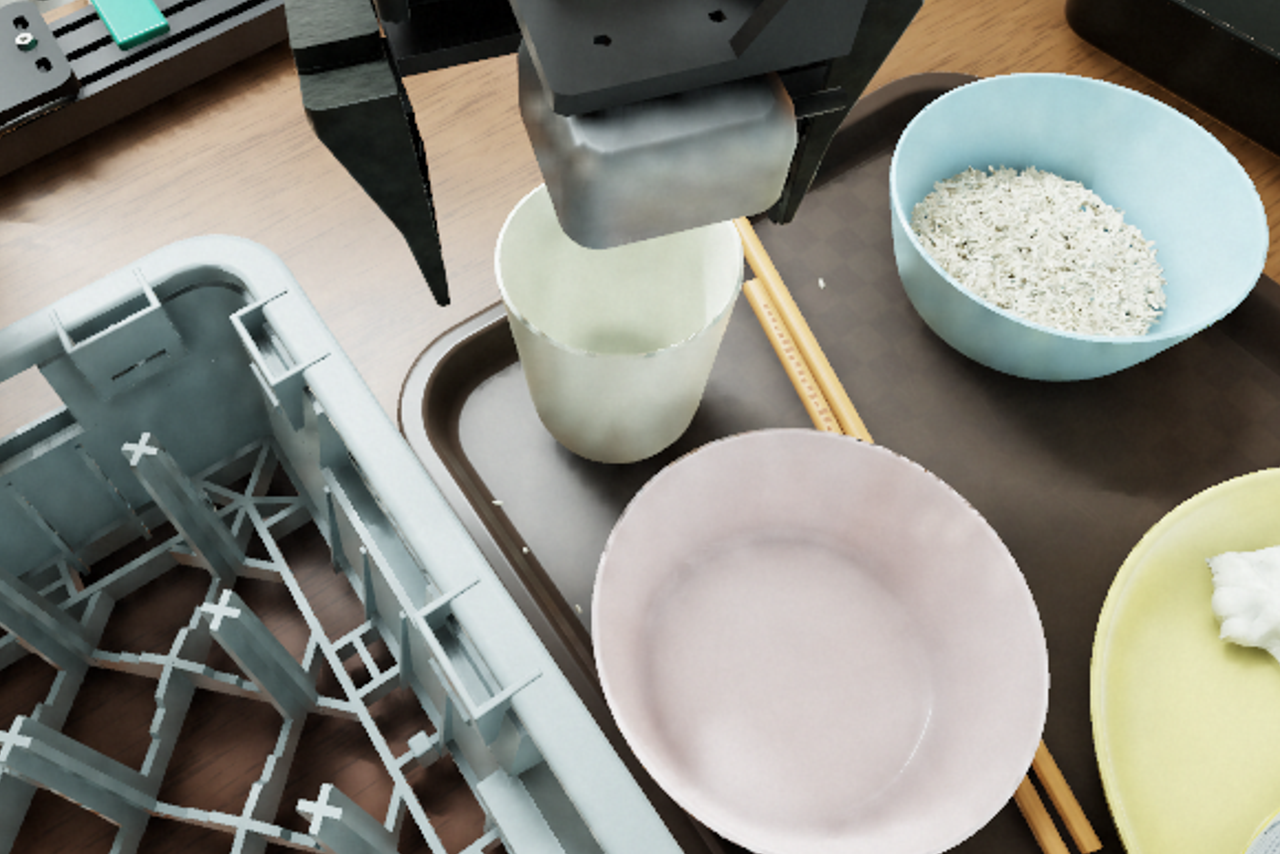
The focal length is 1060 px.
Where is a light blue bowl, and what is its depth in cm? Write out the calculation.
Location: (1221, 237)
Opposite edges: (894, 238), (1264, 210)
Size in the image = √((1264 - 894)² + (238 - 210)²) = 371 px
Actual size ≈ 12.3 cm
Distance from the camera = focal length · actual size / size in the image = 1060 · 12.3 / 371 = 35.1 cm
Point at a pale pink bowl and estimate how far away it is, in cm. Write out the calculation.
Location: (815, 674)
Opposite edges: (672, 798), (967, 503)
Size in the image = √((967 - 672)² + (798 - 503)²) = 417 px
Actual size ≈ 11.8 cm
Distance from the camera = focal length · actual size / size in the image = 1060 · 11.8 / 417 = 30.0 cm
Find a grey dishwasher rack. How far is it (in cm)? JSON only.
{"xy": [40, 508], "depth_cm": 34.1}
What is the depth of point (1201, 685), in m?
0.315
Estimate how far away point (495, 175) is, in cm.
46.4
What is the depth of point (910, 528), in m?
0.323
